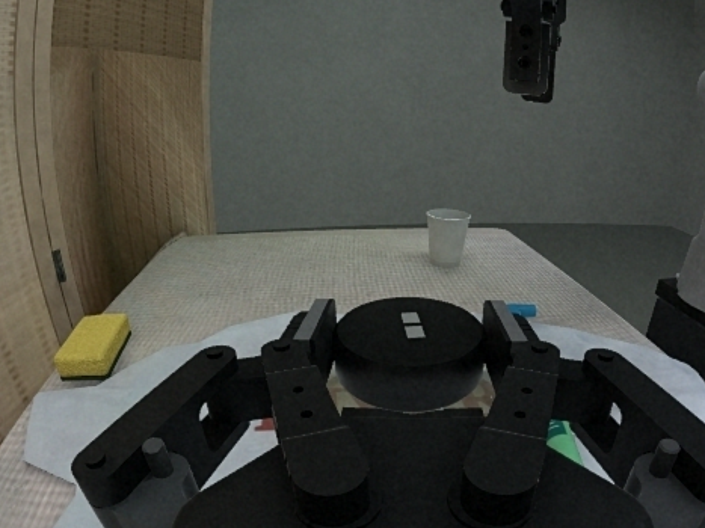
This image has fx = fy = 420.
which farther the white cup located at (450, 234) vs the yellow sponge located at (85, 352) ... the white cup
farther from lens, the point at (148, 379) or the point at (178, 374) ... the point at (148, 379)
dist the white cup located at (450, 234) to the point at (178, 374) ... 56.8 cm
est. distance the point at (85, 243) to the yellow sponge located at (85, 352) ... 24.4 cm
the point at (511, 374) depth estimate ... 8.4 cm
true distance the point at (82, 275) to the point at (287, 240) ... 39.1 cm
